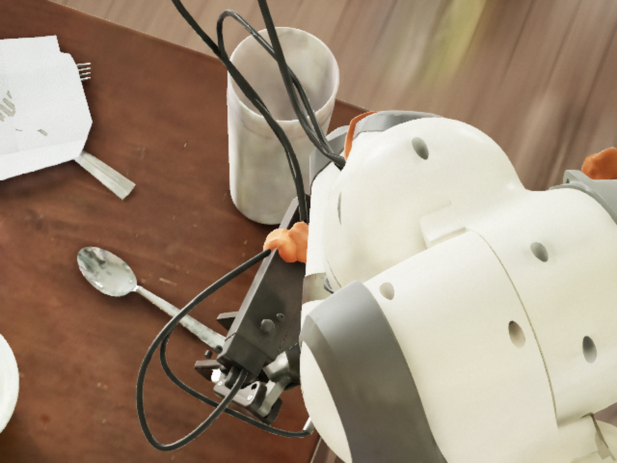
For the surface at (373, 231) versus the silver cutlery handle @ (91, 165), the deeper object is the silver cutlery handle @ (91, 165).
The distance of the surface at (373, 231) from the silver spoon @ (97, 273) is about 76 cm.
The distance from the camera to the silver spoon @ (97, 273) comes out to 188 cm.
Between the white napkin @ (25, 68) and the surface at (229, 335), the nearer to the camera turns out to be the surface at (229, 335).
